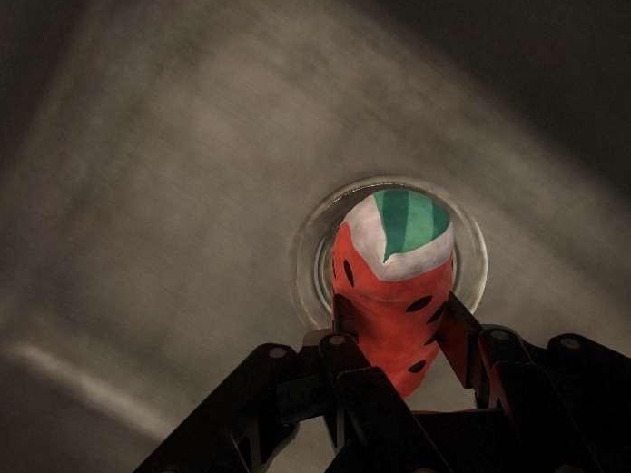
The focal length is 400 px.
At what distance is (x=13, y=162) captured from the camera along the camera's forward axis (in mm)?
197

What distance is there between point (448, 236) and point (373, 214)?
0.074 ft

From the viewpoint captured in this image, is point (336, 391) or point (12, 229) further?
point (12, 229)

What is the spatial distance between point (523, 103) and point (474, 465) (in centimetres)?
16.0

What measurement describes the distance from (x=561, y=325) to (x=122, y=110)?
0.281 meters

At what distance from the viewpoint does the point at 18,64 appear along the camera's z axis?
16.3cm

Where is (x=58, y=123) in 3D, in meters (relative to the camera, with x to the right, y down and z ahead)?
(-0.128, -0.056, 0.200)

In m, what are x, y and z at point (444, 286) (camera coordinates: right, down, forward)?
(0.045, 0.017, 0.140)

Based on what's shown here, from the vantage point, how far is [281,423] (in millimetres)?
117

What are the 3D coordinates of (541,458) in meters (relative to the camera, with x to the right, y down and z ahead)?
(0.041, 0.040, 0.073)

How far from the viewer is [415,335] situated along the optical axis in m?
0.157

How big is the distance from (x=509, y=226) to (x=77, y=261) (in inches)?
9.79

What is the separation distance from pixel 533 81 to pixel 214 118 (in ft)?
0.494

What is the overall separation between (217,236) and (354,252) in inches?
4.99

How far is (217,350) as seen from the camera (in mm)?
249

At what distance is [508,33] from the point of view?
13.4cm

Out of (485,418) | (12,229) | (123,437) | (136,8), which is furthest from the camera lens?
(123,437)

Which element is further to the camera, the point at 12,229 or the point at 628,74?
the point at 12,229

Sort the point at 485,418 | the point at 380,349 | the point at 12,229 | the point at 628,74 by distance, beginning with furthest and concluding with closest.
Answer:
the point at 12,229 → the point at 380,349 → the point at 628,74 → the point at 485,418

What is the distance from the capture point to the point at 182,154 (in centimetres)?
21.7

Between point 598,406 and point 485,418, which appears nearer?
point 485,418

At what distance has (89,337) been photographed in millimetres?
244

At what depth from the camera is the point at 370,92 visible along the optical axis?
8.15 inches
